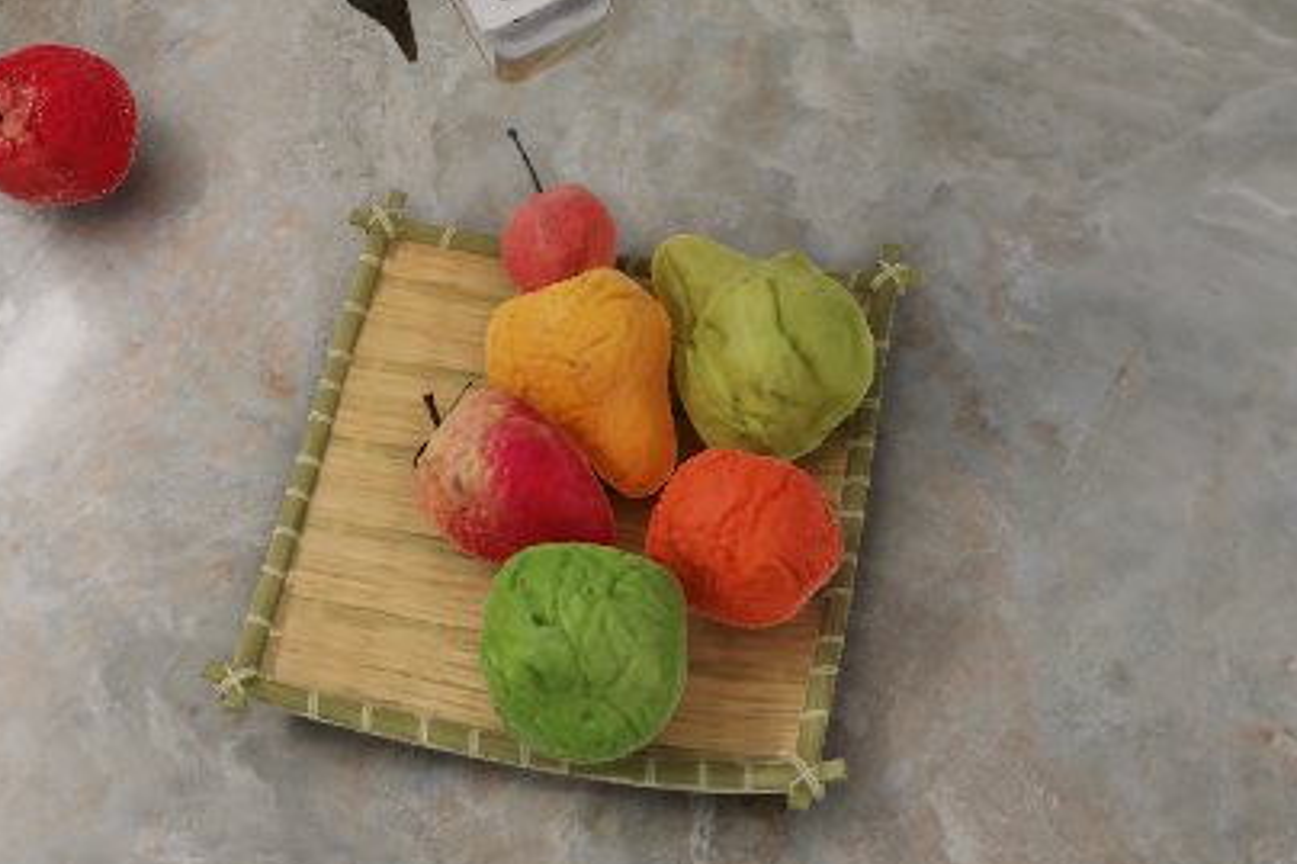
Tell me the distance between the camera and the orange fruit at column 566, row 335. Use inches.
Answer: approximately 33.2 inches
Can I get the width of the green fruit at column 573, row 643 in inches?
Answer: approximately 2.7 inches
